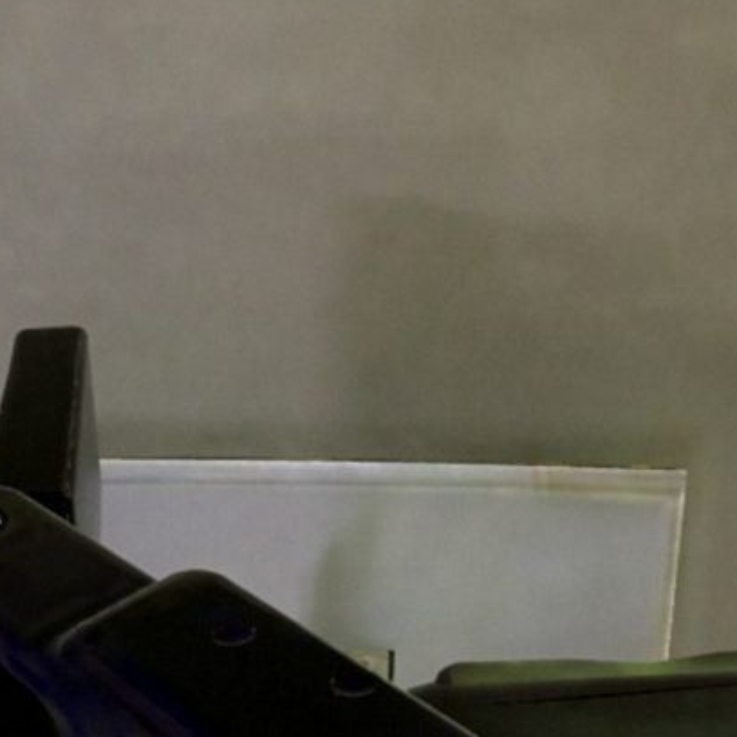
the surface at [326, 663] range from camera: 8.3 centimetres
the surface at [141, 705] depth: 8.4 centimetres
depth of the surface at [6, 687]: 10.8 centimetres
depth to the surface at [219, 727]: 8.1 centimetres
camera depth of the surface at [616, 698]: 9.5 centimetres
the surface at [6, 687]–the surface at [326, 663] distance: 3.6 centimetres
